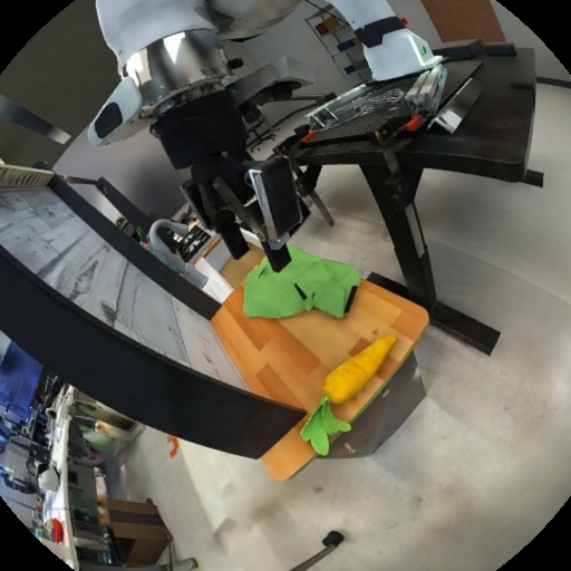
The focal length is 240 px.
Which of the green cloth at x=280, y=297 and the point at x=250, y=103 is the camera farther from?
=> green cloth at x=280, y=297
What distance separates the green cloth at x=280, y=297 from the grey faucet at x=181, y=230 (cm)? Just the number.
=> 39.2
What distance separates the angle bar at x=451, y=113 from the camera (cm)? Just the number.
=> 23.2
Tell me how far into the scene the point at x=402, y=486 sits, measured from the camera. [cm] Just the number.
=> 50.7
